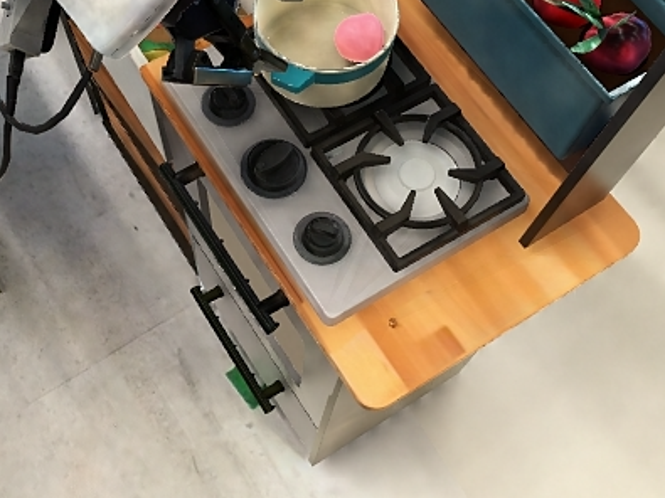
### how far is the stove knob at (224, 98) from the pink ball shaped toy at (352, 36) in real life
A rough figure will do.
Around 12 cm

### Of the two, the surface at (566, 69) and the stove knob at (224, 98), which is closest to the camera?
The surface at (566, 69)

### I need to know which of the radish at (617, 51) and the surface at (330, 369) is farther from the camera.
The surface at (330, 369)

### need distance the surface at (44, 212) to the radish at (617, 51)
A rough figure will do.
Around 99 cm

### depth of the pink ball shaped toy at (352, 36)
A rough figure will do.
Around 69 cm

